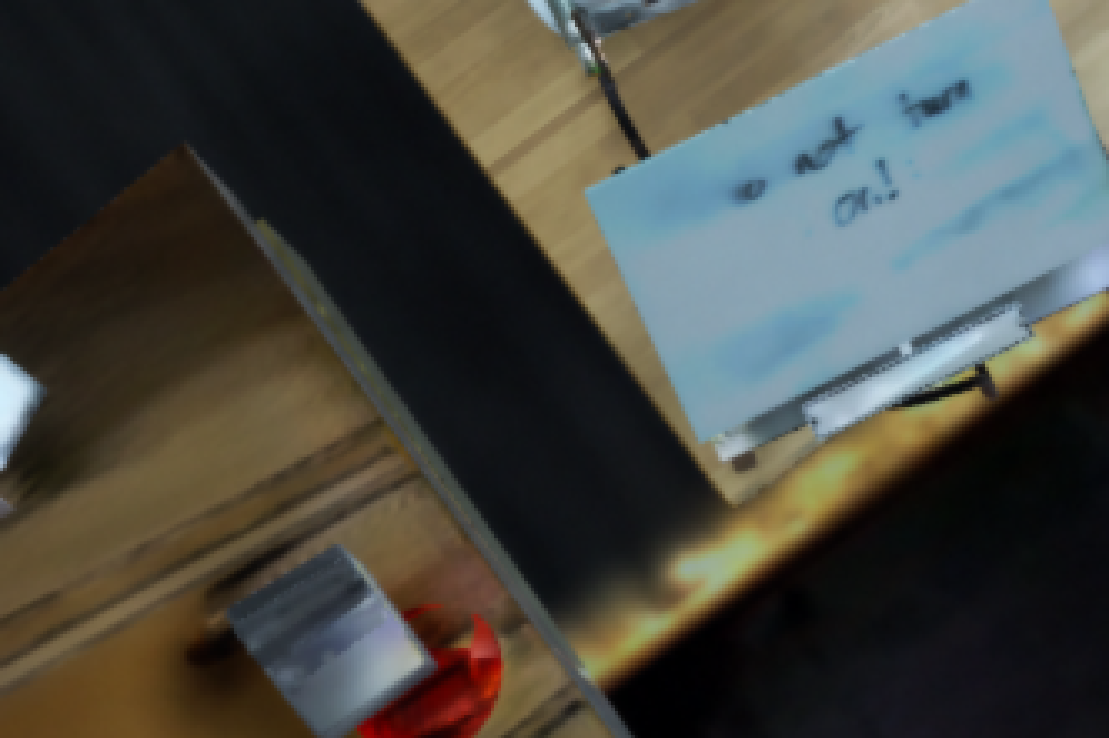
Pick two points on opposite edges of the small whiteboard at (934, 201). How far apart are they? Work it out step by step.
True span ≈ 40.0 cm
Endpoints: (651, 338), (1095, 124)
Span in the image = sqrt((1095 - 651)^2 + (338 - 124)^2) = 493 px
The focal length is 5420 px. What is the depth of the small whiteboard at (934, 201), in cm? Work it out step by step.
Depth = focal length * true span / span in the image = 5420 * 40.0 / 493 = 439.8 cm
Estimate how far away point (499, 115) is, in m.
4.71
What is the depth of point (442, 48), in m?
4.72
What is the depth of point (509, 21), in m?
4.72
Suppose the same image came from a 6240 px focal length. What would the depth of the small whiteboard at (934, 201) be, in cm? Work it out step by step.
Depth = focal length * true span / span in the image = 6240 * 40.0 / 493 = 506.3 cm
